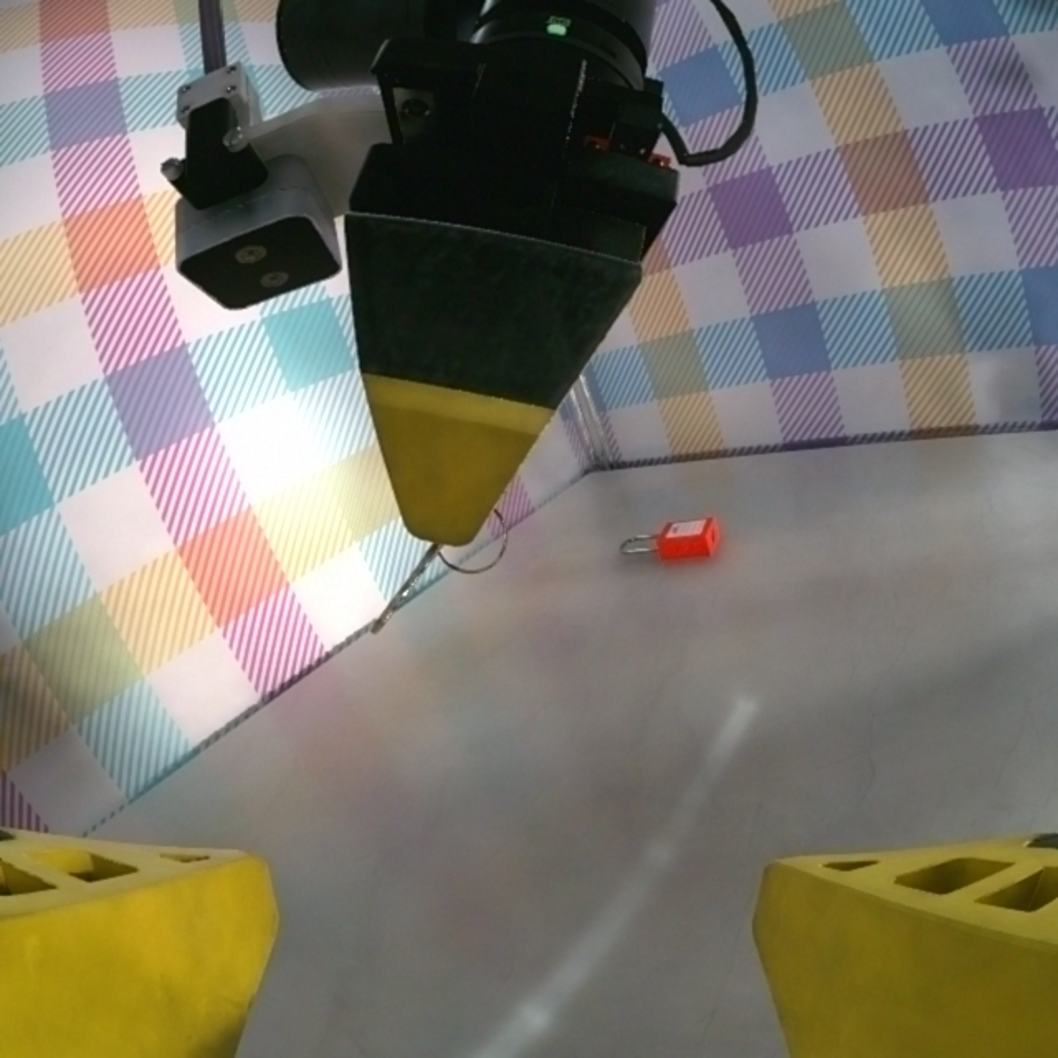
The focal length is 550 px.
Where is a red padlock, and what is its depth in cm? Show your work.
Position in the image: (690, 531)
Edge pixels: (618, 549), (718, 535)
Size in the image = sqrt((718 - 618)**2 + (549 - 535)**2) = 101 px
True size ~ 8.9 cm
Distance from the camera = focal length * true size / size in the image = 550 * 8.9 / 101 = 48.5 cm
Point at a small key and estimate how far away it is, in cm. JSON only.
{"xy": [407, 589], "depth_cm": 12.9}
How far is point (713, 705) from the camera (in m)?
0.275
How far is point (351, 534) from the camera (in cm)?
56.7
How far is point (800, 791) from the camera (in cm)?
20.0
